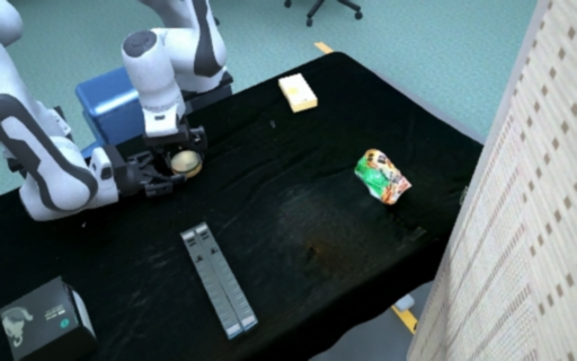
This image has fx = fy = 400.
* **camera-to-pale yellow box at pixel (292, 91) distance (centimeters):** 118.8
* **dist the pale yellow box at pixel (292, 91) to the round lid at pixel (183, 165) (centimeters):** 39.4
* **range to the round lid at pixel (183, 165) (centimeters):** 101.7
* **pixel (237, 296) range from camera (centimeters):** 77.9
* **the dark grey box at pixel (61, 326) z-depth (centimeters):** 68.7
